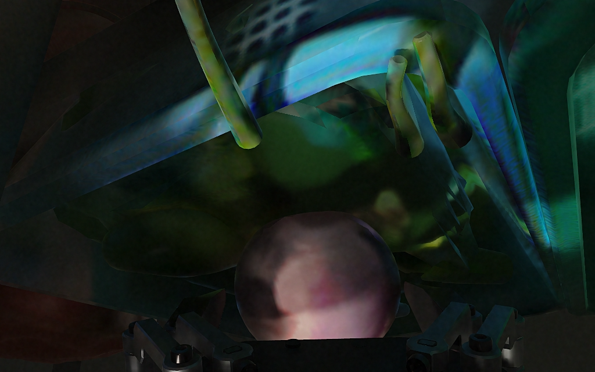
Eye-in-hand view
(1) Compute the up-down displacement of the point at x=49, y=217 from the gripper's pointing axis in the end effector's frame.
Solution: up by 1.3 inches
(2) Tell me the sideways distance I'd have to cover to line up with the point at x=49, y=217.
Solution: left by 5.9 inches
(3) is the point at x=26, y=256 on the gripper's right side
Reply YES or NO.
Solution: NO
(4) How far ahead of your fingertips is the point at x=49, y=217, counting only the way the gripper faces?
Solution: 1.1 inches
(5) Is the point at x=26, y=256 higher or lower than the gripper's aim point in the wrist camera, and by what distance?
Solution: up by 0.5 inches
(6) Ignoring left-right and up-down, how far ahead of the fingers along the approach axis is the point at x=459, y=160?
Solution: 3.8 inches
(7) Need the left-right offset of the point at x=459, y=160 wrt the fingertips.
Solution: right by 4.3 inches
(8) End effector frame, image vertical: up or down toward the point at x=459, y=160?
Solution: up
